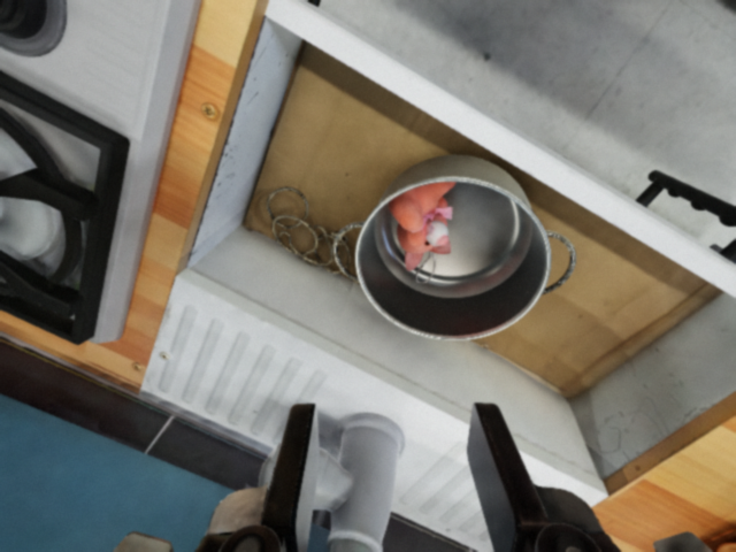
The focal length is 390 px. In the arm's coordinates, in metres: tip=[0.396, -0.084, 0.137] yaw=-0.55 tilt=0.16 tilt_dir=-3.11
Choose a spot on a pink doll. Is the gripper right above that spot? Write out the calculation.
Pink doll: at (419, 211)
Going straight down, the gripper lands at: (412, 233)
Offset right in the image: about 0.003 m
Offset up in the image: about 0.018 m
Image right, in the arm's axes = (cos(yaw), sin(yaw)) = (cos(-0.55), sin(-0.55)) = (0.853, -0.523)
Image up, in the arm's axes = (-sin(yaw), cos(yaw)) = (0.523, 0.853)
Move = offset right * image right + offset up * image up = 0.003 * (0.853, -0.523) + 0.018 * (0.523, 0.853) = (0.012, 0.014) m
Goal = tip + move = (0.396, -0.084) + (0.012, 0.014) = (0.408, -0.070) m
Distance to move = sqrt(0.012^2 + 0.014^2) = 0.018 m
Lined up (within 0.02 m)? 0.018 < 0.02, so yes
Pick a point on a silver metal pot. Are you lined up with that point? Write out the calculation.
Silver metal pot: at (514, 269)
Going straight down, the gripper lands at: (412, 233)
Offset right in the image: about 0.074 m
Offset up in the image: about -0.037 m
Image right, in the arm's axes = (cos(yaw), sin(yaw)) = (cos(-0.55), sin(-0.55)) = (0.853, -0.523)
Image up, in the arm's axes = (-sin(yaw), cos(yaw)) = (0.523, 0.853)
Move = offset right * image right + offset up * image up = 0.074 * (0.853, -0.523) + (-0.037) * (0.523, 0.853) = (0.044, -0.070) m
Goal = tip + move = (0.396, -0.084) + (0.044, -0.070) = (0.440, -0.154) m
Distance to move = sqrt(0.044^2 + (-0.070)^2) = 0.083 m
Lined up (within 0.02 m)? 0.083 >= 0.02, so no
